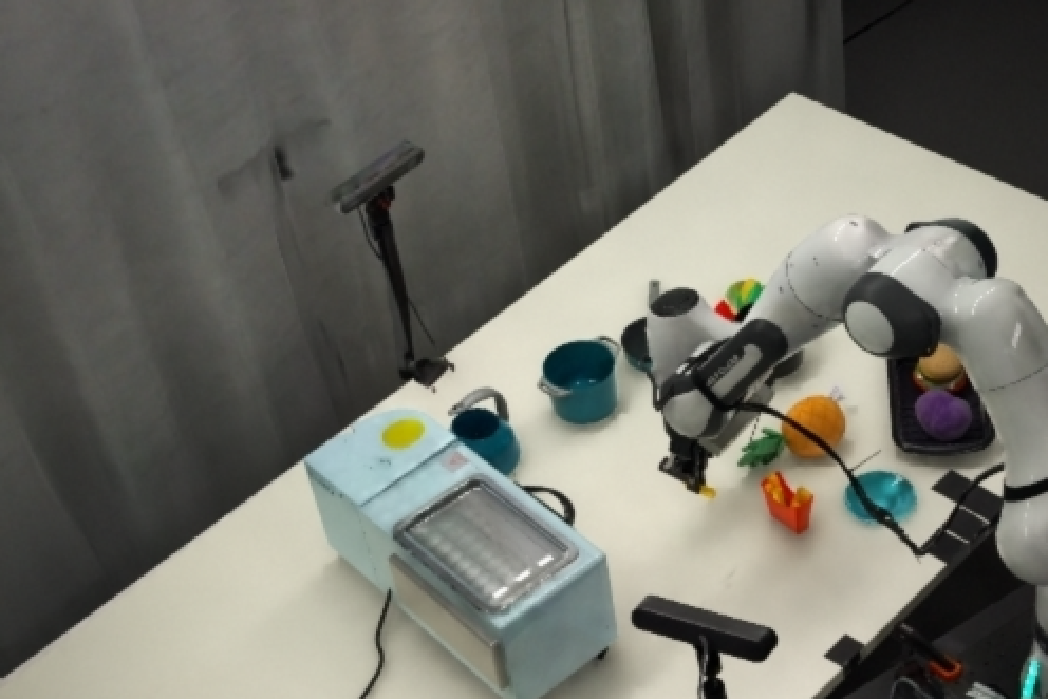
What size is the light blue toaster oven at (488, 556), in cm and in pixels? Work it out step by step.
Physical span: about 49.2 cm
Edge pixels: (346, 432), (603, 658)
Apparent span = sqrt((603 - 346)^2 + (658 - 432)^2) = 342 px
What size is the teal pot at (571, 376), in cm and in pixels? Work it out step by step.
Physical span: about 13.7 cm
Edge pixels: (576, 424), (579, 340)
Apparent span = sqrt((579 - 576)^2 + (424 - 340)^2) = 84 px
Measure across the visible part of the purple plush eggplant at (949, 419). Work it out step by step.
Physical span: about 8.5 cm
Edge pixels: (917, 403), (967, 428)
Apparent span = sqrt((967 - 917)^2 + (428 - 403)^2) = 56 px
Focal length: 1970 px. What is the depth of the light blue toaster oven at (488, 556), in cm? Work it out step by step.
Distance from the camera = focal length * physical span / apparent span = 1970 * 49.2 / 342 = 283.4 cm
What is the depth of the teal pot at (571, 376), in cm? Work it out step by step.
Distance from the camera = focal length * physical span / apparent span = 1970 * 13.7 / 84 = 321.3 cm
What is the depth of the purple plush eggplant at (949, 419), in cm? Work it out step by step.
Distance from the camera = focal length * physical span / apparent span = 1970 * 8.5 / 56 = 299.0 cm
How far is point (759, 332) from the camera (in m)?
2.447
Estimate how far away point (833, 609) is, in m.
2.767
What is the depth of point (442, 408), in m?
3.136
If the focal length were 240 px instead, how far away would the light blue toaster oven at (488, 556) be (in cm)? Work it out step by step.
Distance from the camera = focal length * physical span / apparent span = 240 * 49.2 / 342 = 34.5 cm
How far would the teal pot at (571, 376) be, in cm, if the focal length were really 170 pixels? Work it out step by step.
Distance from the camera = focal length * physical span / apparent span = 170 * 13.7 / 84 = 27.7 cm
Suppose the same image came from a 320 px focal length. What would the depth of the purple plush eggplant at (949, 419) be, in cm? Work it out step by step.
Distance from the camera = focal length * physical span / apparent span = 320 * 8.5 / 56 = 48.6 cm
